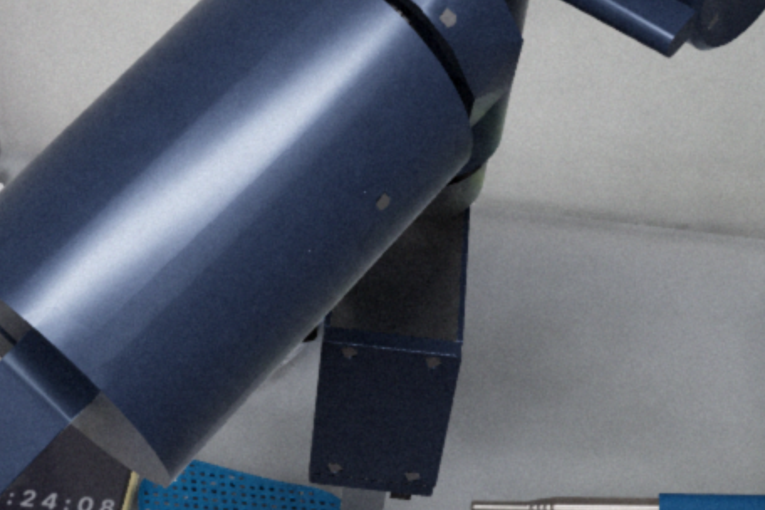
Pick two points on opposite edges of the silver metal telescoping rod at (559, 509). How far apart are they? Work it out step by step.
Actual span ≈ 7.8 cm
Edge pixels: (469, 509), (659, 509)
Span in pixels = 659 - 469 = 190 px
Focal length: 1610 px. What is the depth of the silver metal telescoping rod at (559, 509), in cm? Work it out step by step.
Depth = focal length * actual span / span in pixels = 1610 * 7.8 / 190 = 66.1 cm
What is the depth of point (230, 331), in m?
0.341
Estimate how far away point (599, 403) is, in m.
0.771
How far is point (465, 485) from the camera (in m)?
0.733
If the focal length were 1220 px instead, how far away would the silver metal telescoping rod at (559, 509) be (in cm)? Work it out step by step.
Depth = focal length * actual span / span in pixels = 1220 * 7.8 / 190 = 50.1 cm
